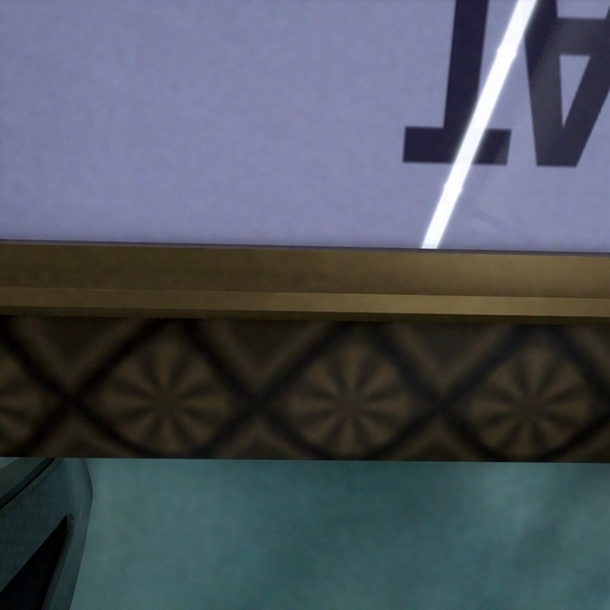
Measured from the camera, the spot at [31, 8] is 5.1cm away.
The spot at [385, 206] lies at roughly 5.8cm from the camera.
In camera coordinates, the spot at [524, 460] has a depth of 6.2cm.
